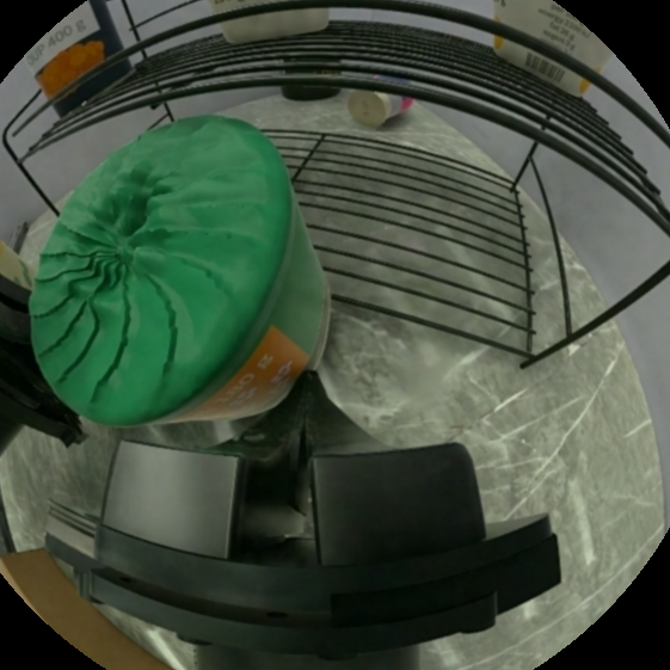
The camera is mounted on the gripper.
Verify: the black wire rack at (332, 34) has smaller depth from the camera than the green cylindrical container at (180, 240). no
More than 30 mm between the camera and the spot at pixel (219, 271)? yes
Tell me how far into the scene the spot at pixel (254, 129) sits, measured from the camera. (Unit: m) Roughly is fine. Looks like 0.07 m.
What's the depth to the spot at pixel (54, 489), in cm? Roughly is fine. I'd estimate 13 cm.
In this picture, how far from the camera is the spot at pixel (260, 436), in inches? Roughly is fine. I'd say 3 in.
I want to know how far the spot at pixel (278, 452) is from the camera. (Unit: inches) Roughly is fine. Depth: 2 in.
